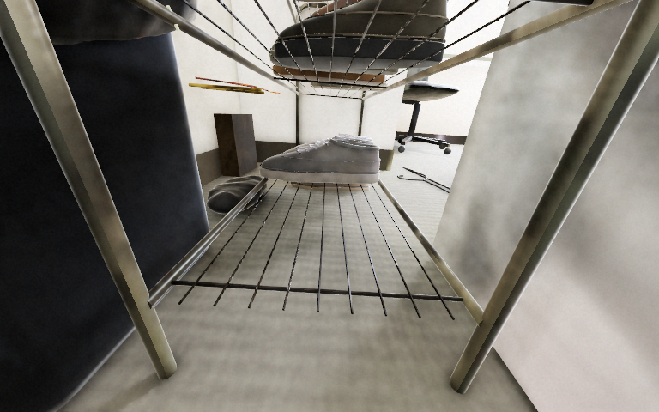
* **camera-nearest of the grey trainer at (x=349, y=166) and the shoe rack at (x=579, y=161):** the shoe rack
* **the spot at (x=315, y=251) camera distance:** 40.3 centimetres
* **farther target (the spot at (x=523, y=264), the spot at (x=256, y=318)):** the spot at (x=256, y=318)
